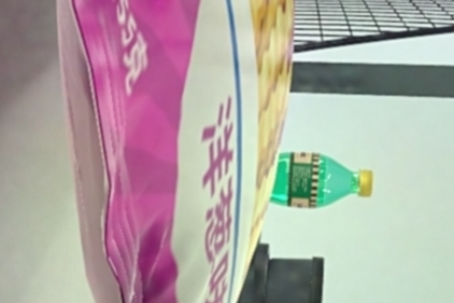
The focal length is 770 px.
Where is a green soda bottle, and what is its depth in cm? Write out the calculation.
Position in the image: (328, 183)
Edge pixels: (313, 208), (317, 153)
Size in the image = √((317 − 313)² + (208 − 153)²) = 55 px
True size ≈ 6.0 cm
Distance from the camera = focal length × true size / size in the image = 770 × 6.0 / 55 = 84.0 cm
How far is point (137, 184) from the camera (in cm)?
10.2
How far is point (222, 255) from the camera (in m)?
0.136
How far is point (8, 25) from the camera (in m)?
0.223
